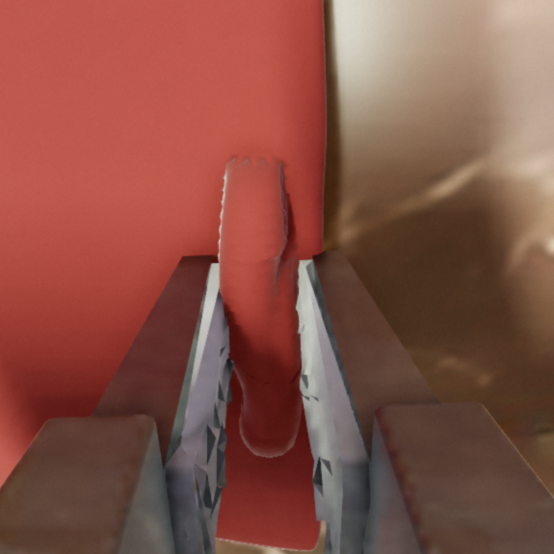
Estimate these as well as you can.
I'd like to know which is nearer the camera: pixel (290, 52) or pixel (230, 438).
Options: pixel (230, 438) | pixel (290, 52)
pixel (290, 52)
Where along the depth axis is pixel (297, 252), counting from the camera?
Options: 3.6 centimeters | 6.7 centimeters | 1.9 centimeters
6.7 centimeters
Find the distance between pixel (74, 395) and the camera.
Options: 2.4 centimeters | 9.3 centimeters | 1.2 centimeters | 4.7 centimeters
9.3 centimeters
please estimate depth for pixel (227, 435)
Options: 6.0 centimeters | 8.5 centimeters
8.5 centimeters
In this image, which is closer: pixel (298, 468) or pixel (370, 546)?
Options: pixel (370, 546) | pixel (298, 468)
pixel (370, 546)
